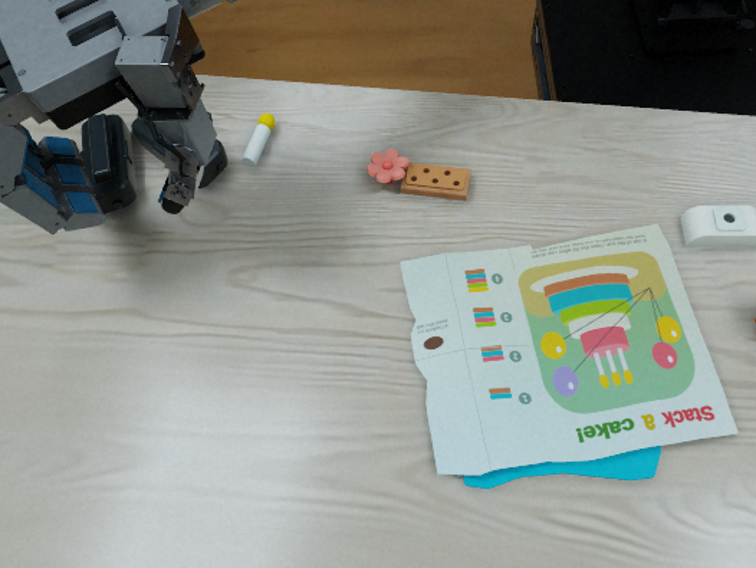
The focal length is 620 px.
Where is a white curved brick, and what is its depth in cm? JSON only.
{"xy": [738, 232], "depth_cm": 54.0}
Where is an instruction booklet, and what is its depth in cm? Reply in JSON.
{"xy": [627, 331], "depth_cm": 51.8}
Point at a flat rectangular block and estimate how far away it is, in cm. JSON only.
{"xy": [439, 177], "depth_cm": 59.3}
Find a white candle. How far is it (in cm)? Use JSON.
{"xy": [259, 135], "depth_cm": 62.6}
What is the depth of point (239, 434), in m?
0.504
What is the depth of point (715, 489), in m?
0.465
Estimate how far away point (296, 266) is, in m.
0.573
